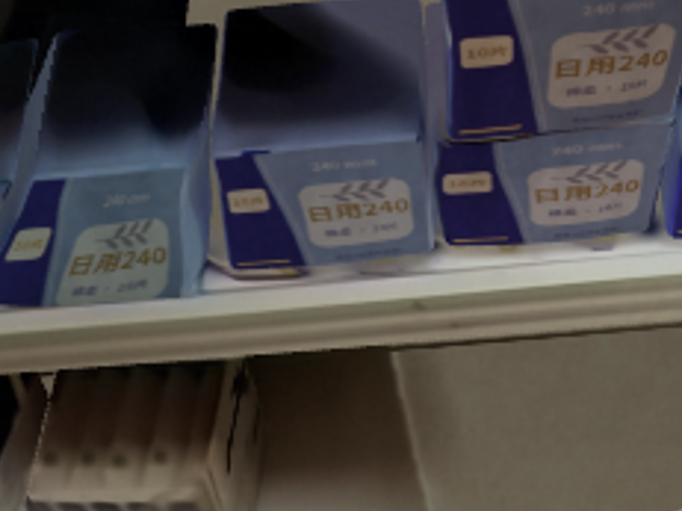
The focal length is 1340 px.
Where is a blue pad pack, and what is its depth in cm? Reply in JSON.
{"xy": [302, 166], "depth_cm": 74.6}
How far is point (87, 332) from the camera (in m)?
0.819
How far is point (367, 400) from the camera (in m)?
1.269
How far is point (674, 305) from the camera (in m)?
0.839
